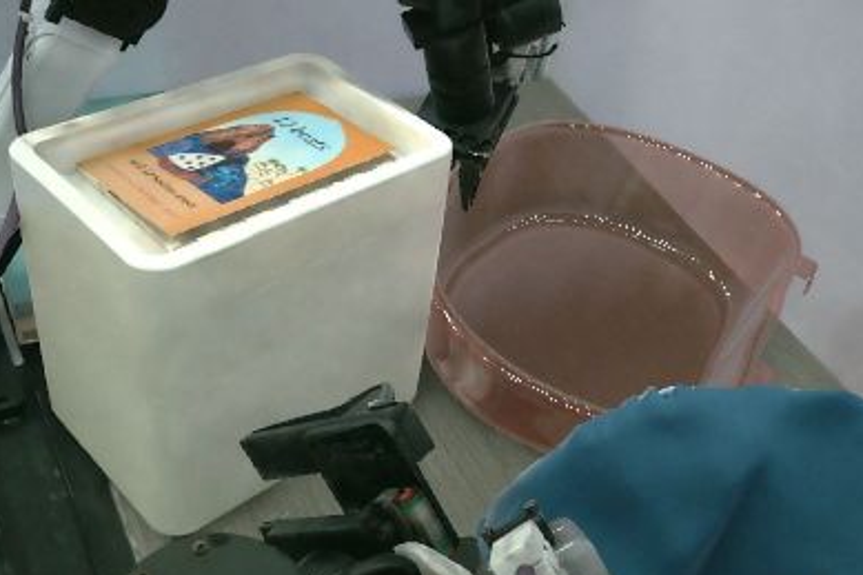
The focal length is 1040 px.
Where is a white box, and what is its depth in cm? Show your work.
Position in the image: (256, 338)
Opposite edges: (42, 353), (441, 233)
Size in the image = sqrt((441 - 42)**2 + (353 - 233)**2) = 417 px
Physical size ~ 32.6 cm
Distance from the camera = focal length * physical size / size in the image = 1040 * 32.6 / 417 = 81.3 cm
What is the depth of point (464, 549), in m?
0.519
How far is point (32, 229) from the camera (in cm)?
74.2
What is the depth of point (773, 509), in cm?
47.9
